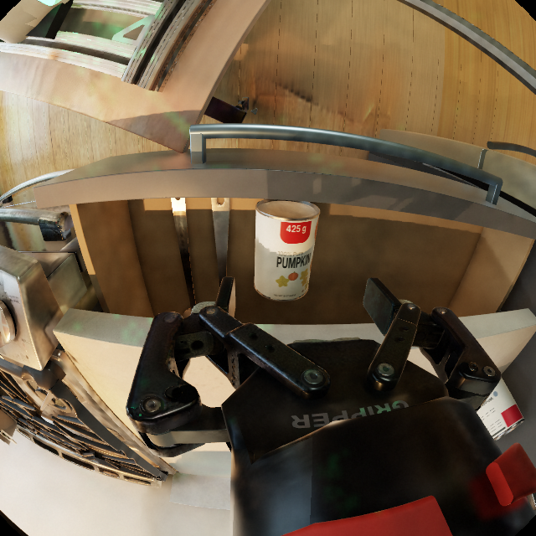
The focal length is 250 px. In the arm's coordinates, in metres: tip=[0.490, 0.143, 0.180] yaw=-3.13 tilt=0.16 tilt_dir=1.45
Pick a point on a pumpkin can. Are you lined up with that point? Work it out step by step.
Pumpkin can: at (291, 261)
Where the gripper would land: (287, 224)
Gap right in the image ≈ 0.009 m
Gap up in the image ≈ -0.045 m
Image right, in the arm's axes = (cos(yaw), sin(yaw)) = (cos(-3.13), sin(-3.13)) = (-1.000, -0.012)
Image up, in the arm's axes = (-sin(yaw), cos(yaw)) = (0.012, -1.000)
Move = gap right × image right + gap up × image up = 0.009 × (-1.000, -0.012) + (-0.045) × (0.012, -1.000) = (-0.010, 0.045) m
Target = tip + move = (0.490, 0.143) + (-0.010, 0.045) = (0.480, 0.188) m
Length of the move = √((-0.010)² + 0.045²) = 0.046 m
Lined up (within 0.02 m)? 0.046 ≥ 0.02, so no
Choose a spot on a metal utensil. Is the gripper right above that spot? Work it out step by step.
Metal utensil: at (219, 233)
Where the gripper would land: (287, 224)
Gap right in the image ≈ -0.083 m
Gap up in the image ≈ -0.043 m
Image right, in the arm's axes = (cos(yaw), sin(yaw)) = (cos(-3.13), sin(-3.13)) = (-1.000, -0.012)
Image up, in the arm's axes = (-sin(yaw), cos(yaw)) = (0.012, -1.000)
Move = gap right × image right + gap up × image up = -0.083 × (-1.000, -0.012) + (-0.043) × (0.012, -1.000) = (0.082, 0.044) m
Target = tip + move = (0.490, 0.143) + (0.082, 0.044) = (0.572, 0.187) m
Length of the move = √(0.082² + 0.044²) = 0.093 m
Lined up (within 0.02 m)? 0.093 ≥ 0.02, so no
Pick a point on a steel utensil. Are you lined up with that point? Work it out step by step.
Steel utensil: at (182, 224)
Where the gripper would land: (287, 224)
Gap right in the image ≈ -0.136 m
Gap up in the image ≈ -0.031 m
Image right, in the arm's axes = (cos(yaw), sin(yaw)) = (cos(-3.13), sin(-3.13)) = (-1.000, -0.012)
Image up, in the arm's axes = (-sin(yaw), cos(yaw)) = (0.012, -1.000)
Move = gap right × image right + gap up × image up = -0.136 × (-1.000, -0.012) + (-0.031) × (0.012, -1.000) = (0.136, 0.033) m
Target = tip + move = (0.490, 0.143) + (0.136, 0.033) = (0.626, 0.176) m
Length of the move = √(0.136² + 0.033²) = 0.140 m
Lined up (within 0.02 m)? 0.140 ≥ 0.02, so no
